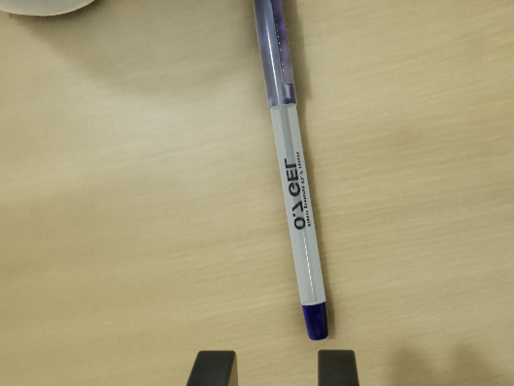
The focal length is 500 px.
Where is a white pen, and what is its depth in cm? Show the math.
Location: (296, 170)
Edges: (282, 105), (319, 340)
Size in pixels = √((319 - 282)² + (340 - 105)²) = 238 px
Actual size ≈ 8.9 cm
Distance = focal length × actual size / size in pixels = 500 × 8.9 / 238 = 18.7 cm
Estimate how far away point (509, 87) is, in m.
0.184
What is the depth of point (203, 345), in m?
0.206
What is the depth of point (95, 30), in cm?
19.8
